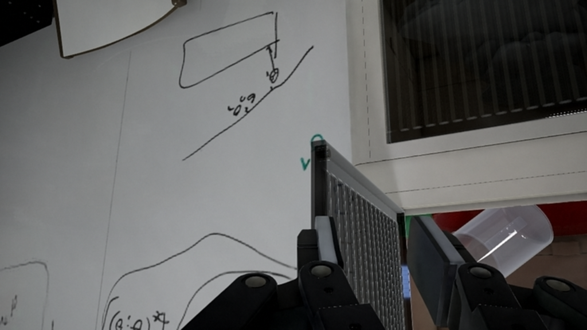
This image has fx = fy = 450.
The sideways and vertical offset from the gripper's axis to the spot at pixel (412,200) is 7.7 cm right and 6.3 cm down.
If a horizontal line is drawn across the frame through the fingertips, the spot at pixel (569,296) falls below it.
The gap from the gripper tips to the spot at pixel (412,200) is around 23.2 cm.
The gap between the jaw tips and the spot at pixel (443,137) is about 24.7 cm.
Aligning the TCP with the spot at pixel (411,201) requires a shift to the right.
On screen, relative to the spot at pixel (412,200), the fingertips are lower.
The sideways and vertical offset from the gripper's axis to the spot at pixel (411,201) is 7.6 cm right and 6.5 cm down.
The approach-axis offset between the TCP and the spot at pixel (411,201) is 20.8 cm.
